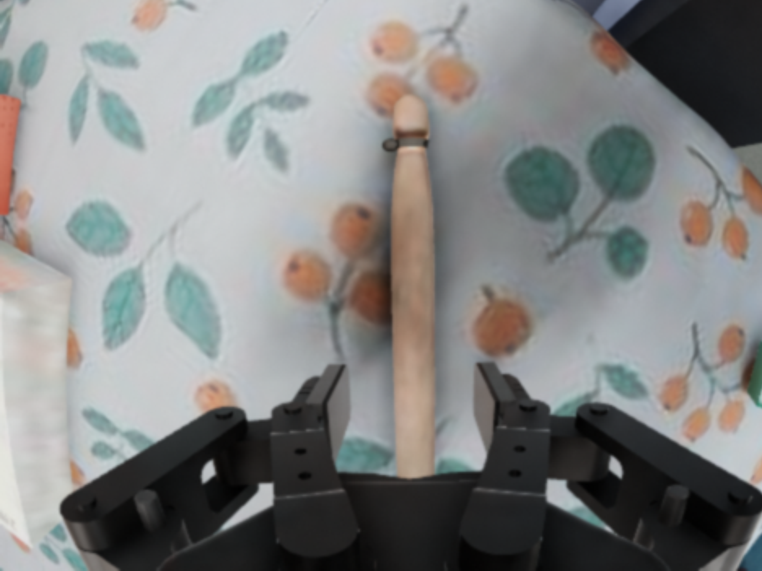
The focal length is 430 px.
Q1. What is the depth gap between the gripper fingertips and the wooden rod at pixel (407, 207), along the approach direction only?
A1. 0.6 inches.

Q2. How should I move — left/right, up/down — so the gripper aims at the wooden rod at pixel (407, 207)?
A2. Left 0.0 inches, then up 2.6 inches.

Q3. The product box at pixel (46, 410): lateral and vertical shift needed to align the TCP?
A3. Left 7.8 inches, then down 1.4 inches.

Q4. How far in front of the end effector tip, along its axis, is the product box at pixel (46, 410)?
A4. 0.4 inches.

